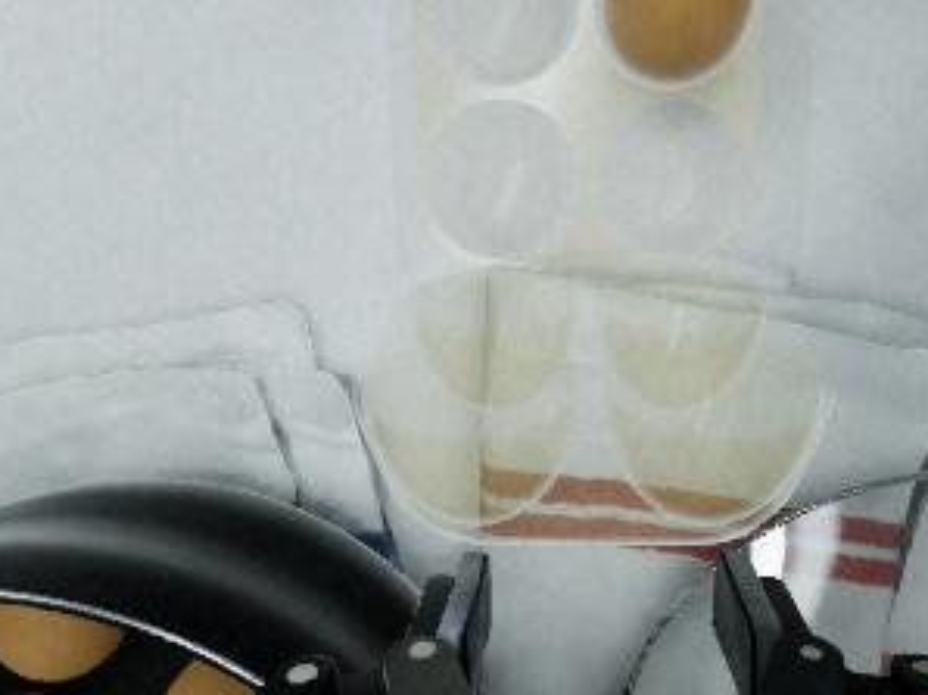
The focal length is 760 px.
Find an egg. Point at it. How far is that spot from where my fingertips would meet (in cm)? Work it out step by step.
Where the fingertips would meet: at (602, 578), depth: about 18.2 cm
Egg: at (674, 38), depth: about 20.0 cm
Forward = object depth - fingertip depth = 20.0 - 18.2 = 1.8 cm
Right of the fingertips: about 2.0 cm
Down from the fingertips: about -13.5 cm
Straight-line distance = sqrt(forward^2 + right^2 + down^2) = sqrt(1.8^2 + 2.0^2 + (-13.5)^2) = 13.8 cm
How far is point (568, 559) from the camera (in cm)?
26.9
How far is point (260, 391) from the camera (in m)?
0.256
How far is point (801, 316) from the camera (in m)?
0.255
